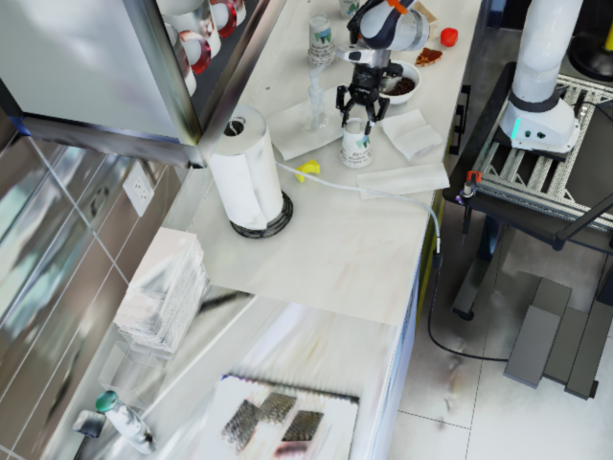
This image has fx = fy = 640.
[INFO] true distance the white paper @ (416,176) to the point at (511,299): 3.1 ft
[INFO] the point at (611,57) camera depth: 9.8 ft
[INFO] camera-to-clear container @ (124,368) distance: 4.7 ft
[INFO] d(the clear container @ (124,368), the black round wire holder @ (285,197)): 1.9 ft
[INFO] sensor-to-white paper @ (416,176) distance: 5.5 ft
